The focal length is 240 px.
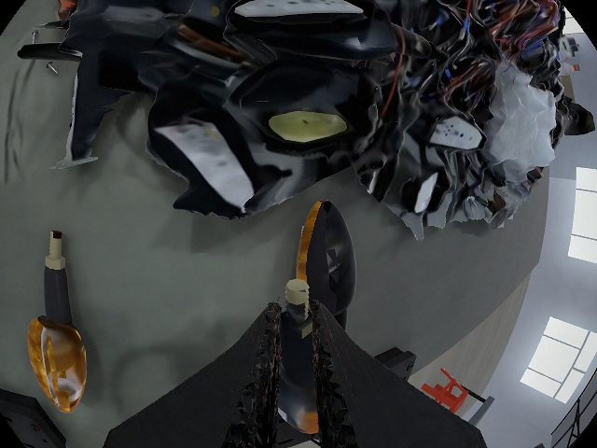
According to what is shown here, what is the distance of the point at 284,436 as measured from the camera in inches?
6.10

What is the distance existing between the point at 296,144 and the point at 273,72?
0.131 feet

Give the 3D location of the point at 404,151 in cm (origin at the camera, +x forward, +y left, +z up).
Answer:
(19.2, -9.2, 6.3)

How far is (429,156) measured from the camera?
8.06 inches

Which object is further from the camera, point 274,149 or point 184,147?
point 274,149

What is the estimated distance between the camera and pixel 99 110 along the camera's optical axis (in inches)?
3.14

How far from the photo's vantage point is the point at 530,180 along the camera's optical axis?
0.226 meters

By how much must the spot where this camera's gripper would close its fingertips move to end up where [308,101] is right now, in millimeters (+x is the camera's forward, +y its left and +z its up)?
(36, -7, 108)

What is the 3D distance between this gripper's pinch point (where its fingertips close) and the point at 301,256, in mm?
48

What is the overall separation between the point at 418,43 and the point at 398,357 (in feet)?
0.881

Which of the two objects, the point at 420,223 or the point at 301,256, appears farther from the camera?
the point at 420,223

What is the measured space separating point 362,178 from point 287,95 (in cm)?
6.4

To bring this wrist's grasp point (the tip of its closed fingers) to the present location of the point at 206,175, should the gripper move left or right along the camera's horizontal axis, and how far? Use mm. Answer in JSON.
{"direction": "left", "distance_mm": 39}

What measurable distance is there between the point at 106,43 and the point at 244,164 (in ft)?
0.314

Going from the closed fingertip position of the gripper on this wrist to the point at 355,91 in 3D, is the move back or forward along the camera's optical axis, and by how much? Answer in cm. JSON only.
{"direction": "forward", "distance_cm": 3.3}

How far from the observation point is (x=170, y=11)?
0.307 ft

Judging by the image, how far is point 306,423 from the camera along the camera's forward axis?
95 millimetres

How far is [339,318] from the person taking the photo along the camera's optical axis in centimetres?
14.6

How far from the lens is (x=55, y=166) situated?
71 mm

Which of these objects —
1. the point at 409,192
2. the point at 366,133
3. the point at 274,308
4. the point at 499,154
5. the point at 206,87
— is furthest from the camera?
the point at 499,154

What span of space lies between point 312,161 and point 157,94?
101 millimetres

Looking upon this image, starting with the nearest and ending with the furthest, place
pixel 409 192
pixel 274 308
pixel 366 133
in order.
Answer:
pixel 274 308 < pixel 366 133 < pixel 409 192

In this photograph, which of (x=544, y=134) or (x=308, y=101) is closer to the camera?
(x=308, y=101)

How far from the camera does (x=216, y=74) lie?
0.115m

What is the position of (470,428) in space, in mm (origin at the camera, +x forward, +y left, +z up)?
(21, -26, -31)

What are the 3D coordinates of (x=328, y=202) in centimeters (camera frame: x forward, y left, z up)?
(13.9, -1.8, 1.3)
